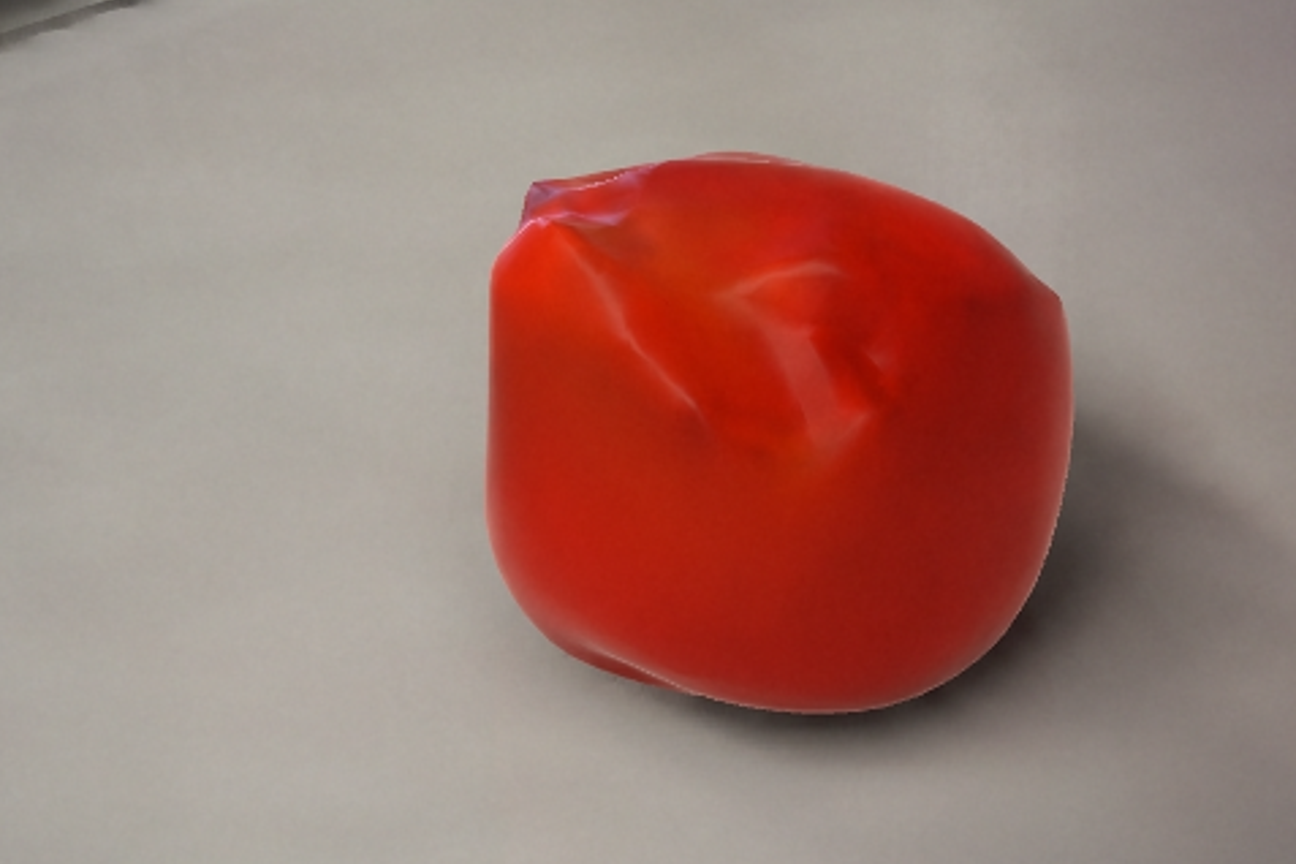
check: width of the red toy tomato < 3 cm?
Answer: no
Distance of the red toy tomato from the lens? I need it in centimeters. Use a full sentence.
Answer: The red toy tomato has a depth from the camera of 41.2 cm.
